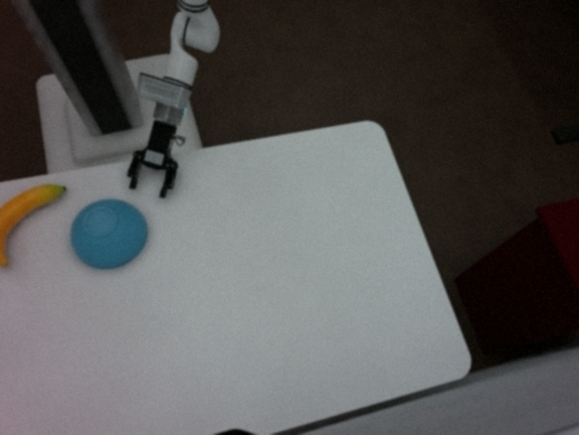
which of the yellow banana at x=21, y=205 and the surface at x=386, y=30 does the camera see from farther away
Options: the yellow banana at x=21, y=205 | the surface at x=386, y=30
the surface at x=386, y=30
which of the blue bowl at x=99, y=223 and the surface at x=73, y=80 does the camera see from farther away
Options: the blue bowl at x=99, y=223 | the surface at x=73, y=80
the surface at x=73, y=80
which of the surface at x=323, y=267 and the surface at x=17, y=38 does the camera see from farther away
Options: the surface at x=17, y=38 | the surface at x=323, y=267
the surface at x=17, y=38
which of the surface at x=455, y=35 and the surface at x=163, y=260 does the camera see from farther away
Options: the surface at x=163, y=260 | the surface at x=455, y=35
the surface at x=455, y=35
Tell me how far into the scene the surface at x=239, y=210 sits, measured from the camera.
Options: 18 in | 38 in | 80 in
38 in
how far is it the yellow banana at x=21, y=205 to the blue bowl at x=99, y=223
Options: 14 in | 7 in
7 in
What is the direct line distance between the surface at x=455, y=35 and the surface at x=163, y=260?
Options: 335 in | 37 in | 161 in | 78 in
78 in
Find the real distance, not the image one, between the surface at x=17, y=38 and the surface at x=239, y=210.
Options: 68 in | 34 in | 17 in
68 in
